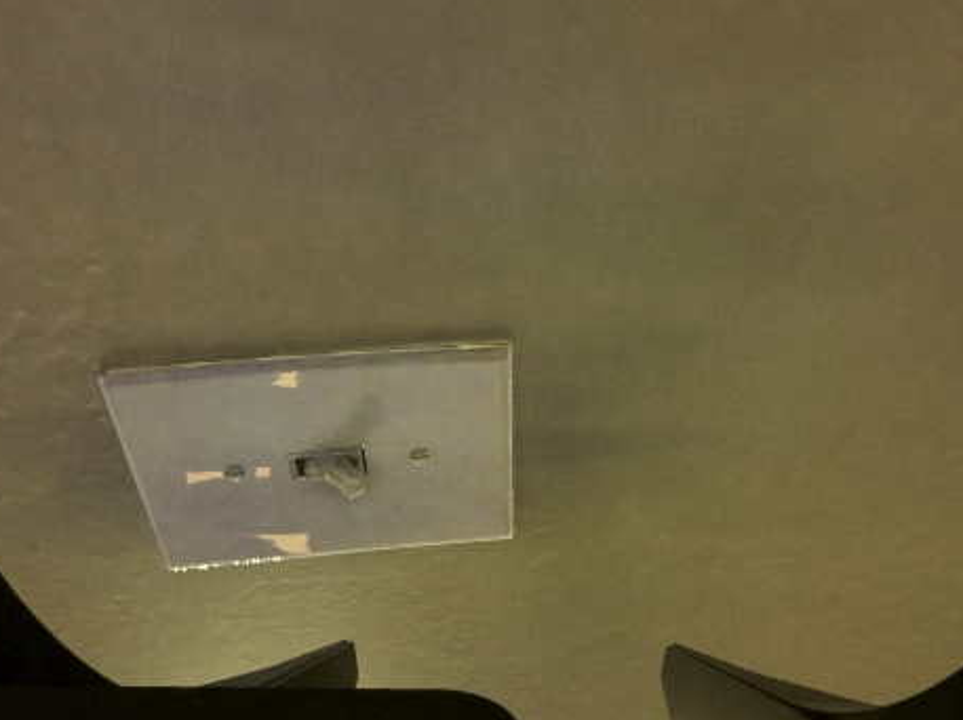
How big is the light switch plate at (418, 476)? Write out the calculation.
Actual size ≈ 12.2 cm
Edges: (131, 470), (511, 441)
Apparent size = √((511 - 131)² + (470 - 441)²) = 381 px
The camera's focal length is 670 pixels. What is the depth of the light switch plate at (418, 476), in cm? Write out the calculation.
Depth = focal length × actual size / apparent size = 670 × 12.2 / 381 = 21.5 cm
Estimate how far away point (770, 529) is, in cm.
26.8
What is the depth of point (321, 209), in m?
0.18
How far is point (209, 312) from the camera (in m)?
0.19
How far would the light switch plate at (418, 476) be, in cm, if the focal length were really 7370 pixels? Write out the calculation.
Depth = focal length × actual size / apparent size = 7370 × 12.2 / 381 = 236.0 cm
